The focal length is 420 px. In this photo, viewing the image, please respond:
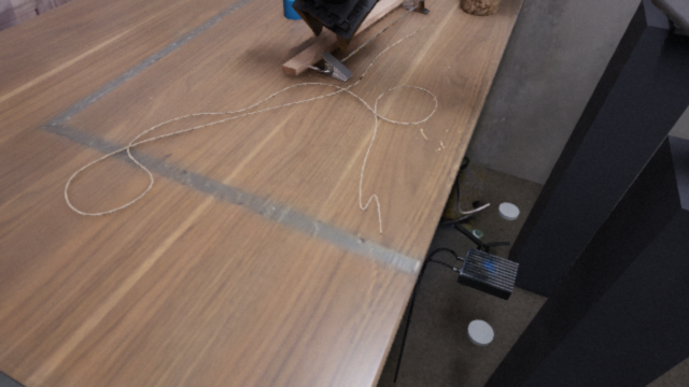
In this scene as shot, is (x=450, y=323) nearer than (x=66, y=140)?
No

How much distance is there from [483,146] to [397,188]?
1.397m

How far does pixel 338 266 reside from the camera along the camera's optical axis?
379 mm

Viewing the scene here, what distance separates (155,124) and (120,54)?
0.198 meters

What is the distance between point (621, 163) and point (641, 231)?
1.733 ft

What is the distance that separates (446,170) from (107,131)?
400 millimetres

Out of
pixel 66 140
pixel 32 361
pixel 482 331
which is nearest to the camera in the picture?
pixel 32 361

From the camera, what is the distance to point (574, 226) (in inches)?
44.51

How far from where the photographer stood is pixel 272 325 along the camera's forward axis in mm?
337

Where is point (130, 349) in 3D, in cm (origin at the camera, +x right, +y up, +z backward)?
(-16.2, -11.9, -31.9)

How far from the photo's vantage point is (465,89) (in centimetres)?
59.3

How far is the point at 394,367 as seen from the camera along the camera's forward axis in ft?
3.889

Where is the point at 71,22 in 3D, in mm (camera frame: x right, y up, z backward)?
(-451, 284, -697)

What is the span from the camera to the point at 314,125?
523 mm

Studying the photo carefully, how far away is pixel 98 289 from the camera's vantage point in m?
0.354

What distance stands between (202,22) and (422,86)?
39.5 centimetres

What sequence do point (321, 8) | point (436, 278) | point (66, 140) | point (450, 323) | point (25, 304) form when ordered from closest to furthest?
point (25, 304), point (66, 140), point (321, 8), point (450, 323), point (436, 278)

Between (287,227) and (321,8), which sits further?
(321,8)

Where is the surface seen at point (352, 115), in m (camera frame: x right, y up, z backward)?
(0.010, 0.100, -0.540)

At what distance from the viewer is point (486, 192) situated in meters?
1.684

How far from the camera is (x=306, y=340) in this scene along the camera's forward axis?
1.080ft

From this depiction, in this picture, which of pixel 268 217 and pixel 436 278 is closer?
pixel 268 217

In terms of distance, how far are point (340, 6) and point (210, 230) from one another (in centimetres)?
33.9
